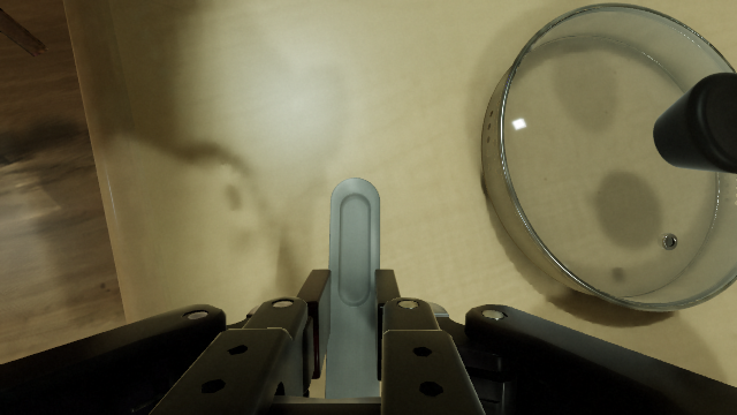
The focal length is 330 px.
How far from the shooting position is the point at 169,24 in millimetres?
212

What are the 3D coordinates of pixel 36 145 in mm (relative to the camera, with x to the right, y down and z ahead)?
(-880, -163, 885)

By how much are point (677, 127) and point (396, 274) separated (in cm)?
17.2

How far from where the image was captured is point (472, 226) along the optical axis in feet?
0.74

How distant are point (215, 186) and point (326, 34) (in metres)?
0.12

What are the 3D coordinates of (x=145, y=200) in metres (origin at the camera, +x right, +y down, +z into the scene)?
(-0.131, -0.004, 0.196)

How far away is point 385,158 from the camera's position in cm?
22.3

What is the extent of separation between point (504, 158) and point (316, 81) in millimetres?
130

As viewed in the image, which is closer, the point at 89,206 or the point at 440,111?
the point at 440,111

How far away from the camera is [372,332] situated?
0.12 metres

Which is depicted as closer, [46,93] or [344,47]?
[344,47]

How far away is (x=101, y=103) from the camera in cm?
19.9

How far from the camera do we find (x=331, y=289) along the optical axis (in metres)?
0.12

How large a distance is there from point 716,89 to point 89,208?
1.17 m

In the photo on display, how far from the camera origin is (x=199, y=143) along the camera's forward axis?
20.5cm

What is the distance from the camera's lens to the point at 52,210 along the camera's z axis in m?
0.87

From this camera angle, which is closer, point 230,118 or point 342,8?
point 230,118
